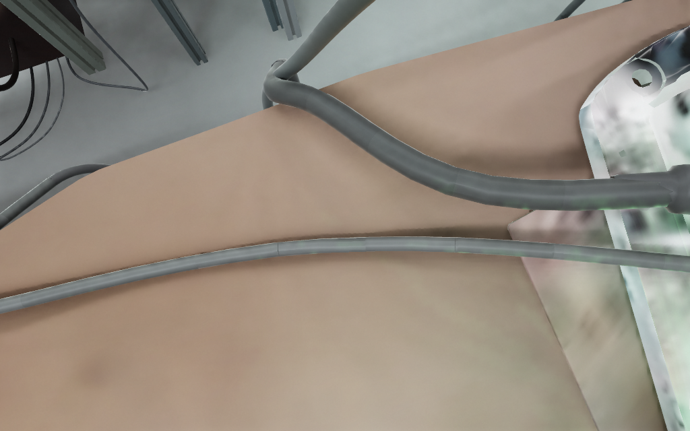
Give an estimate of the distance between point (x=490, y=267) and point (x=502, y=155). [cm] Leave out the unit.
5.1
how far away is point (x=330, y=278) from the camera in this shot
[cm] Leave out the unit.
18.8
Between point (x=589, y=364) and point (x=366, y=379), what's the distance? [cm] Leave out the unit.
9.1
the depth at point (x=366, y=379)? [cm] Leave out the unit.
17.9
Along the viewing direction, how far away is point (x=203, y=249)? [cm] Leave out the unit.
19.3
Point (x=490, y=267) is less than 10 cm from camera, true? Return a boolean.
false
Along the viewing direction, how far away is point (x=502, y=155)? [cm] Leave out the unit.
19.5
